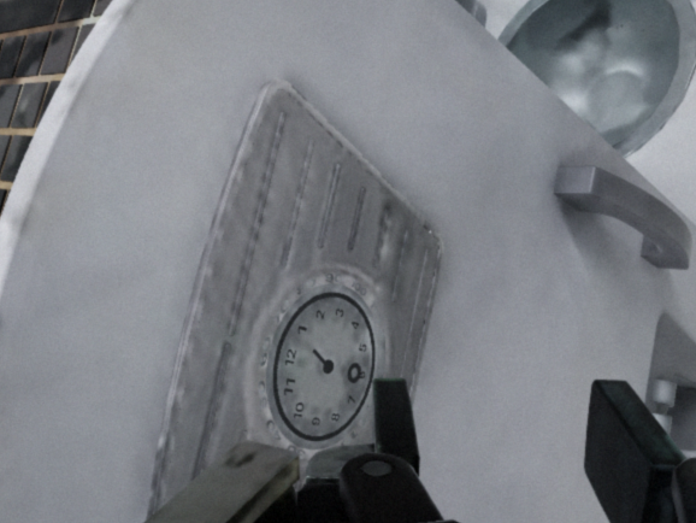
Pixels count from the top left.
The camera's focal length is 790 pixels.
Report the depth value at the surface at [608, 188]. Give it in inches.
approximately 13 inches
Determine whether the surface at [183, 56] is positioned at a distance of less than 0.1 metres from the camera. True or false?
false
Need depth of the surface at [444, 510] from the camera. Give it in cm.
approximately 28 centimetres
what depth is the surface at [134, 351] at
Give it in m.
approximately 0.18 metres
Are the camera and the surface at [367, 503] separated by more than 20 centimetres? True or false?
false
